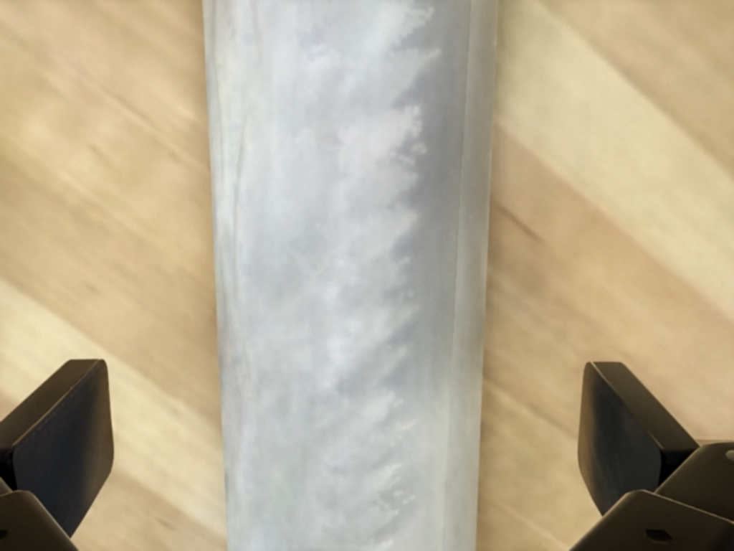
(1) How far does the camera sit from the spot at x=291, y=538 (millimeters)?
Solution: 150 mm from the camera.
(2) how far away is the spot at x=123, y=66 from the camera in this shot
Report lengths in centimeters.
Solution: It's roughly 17.8 cm from the lens.
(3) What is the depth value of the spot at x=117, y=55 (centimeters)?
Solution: I'd estimate 17.8 cm.
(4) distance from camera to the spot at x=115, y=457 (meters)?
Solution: Estimated at 0.206 m.
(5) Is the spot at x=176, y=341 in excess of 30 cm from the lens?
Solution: nope
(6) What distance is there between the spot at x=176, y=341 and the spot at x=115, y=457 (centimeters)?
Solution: Best guess: 3.8 cm.
